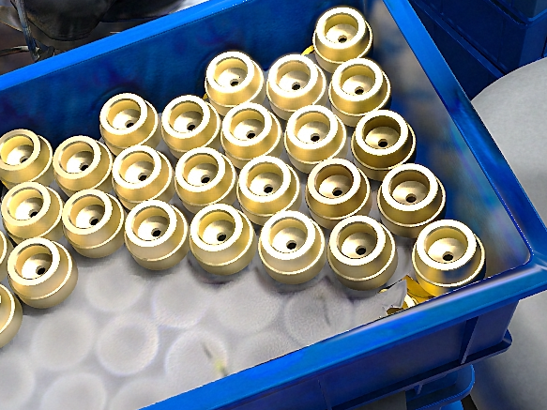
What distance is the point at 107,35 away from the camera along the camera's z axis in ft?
2.407

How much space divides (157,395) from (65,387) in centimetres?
5.6

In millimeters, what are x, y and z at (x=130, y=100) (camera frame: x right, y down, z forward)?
(-95, -69, 526)

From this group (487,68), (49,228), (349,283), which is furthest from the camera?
(487,68)

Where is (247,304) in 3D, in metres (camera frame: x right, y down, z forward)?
(-0.016, 0.060, 0.478)

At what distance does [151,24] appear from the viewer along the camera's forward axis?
19.93 inches

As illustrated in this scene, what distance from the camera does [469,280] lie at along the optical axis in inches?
17.20

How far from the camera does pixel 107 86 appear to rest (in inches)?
20.67

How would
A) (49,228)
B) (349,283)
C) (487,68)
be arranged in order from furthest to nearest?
(487,68)
(49,228)
(349,283)

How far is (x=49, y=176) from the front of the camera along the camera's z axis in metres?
0.530

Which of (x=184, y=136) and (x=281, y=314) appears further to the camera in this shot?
(x=184, y=136)

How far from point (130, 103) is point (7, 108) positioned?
79 millimetres

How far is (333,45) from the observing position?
51.6 cm

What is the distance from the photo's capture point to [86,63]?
50.3 cm

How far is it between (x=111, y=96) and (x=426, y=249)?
235mm

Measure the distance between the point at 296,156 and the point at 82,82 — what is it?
0.148m

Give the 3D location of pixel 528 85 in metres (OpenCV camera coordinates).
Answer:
(0.307, -0.144, 0.957)

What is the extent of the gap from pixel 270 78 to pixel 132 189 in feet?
0.376

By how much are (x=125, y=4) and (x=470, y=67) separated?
68.5cm

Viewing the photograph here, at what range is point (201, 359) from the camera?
46.6cm

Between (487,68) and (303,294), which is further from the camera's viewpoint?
(487,68)

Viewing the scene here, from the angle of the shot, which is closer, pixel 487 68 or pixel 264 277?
pixel 264 277

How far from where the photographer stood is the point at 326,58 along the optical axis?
1.728 ft
